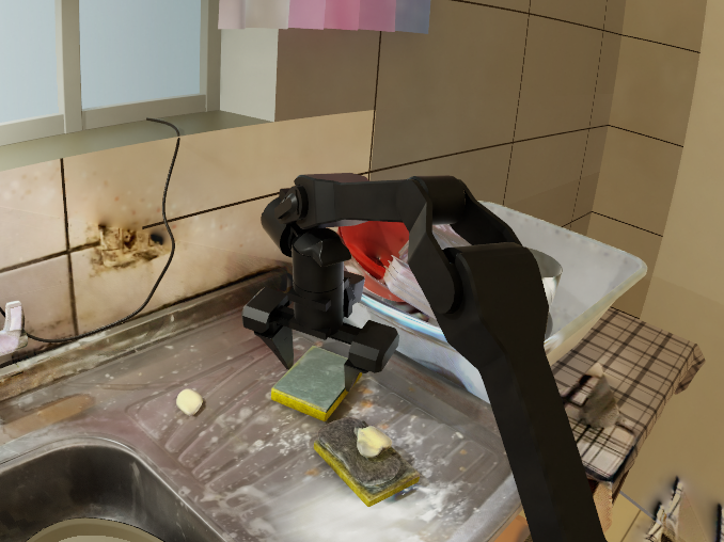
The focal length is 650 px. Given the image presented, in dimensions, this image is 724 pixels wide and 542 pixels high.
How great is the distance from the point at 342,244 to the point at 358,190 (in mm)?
101

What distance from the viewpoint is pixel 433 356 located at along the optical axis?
853mm

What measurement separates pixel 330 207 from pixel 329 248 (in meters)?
0.054

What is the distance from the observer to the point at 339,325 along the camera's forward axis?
0.747m

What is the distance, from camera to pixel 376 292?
95.8cm

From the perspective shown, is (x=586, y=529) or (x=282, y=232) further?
(x=282, y=232)

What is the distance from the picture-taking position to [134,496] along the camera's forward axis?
68.9cm

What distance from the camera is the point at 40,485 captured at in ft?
2.116

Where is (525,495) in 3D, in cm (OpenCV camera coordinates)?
(11.6, 15.2, 41.9)

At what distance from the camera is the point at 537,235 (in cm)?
125.4

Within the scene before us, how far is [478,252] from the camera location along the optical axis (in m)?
0.452

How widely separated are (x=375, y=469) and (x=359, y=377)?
0.600 ft

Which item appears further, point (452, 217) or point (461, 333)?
point (452, 217)

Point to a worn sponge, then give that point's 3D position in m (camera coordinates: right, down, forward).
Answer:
(387, 466), at (0.030, 0.212, 0.682)

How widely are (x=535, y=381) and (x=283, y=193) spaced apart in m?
0.416

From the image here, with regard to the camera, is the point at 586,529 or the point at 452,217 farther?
the point at 452,217

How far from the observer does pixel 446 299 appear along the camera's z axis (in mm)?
448

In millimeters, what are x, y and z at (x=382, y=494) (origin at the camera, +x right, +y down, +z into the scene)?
(25, 236, 657)
